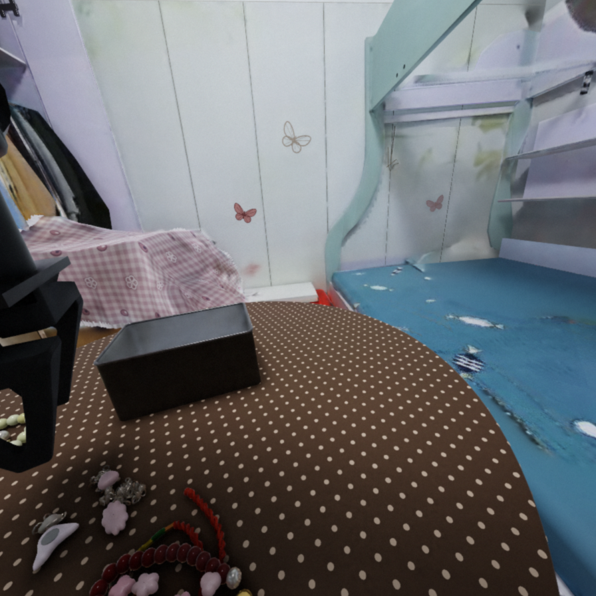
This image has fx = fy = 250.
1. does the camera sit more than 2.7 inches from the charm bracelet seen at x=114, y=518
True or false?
true
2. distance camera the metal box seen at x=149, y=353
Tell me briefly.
Maybe 9.3 inches.
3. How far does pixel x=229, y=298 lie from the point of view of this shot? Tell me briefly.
Somewhere near 48.9 inches.
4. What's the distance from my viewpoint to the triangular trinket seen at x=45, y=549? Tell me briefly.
5.8 inches, roughly.
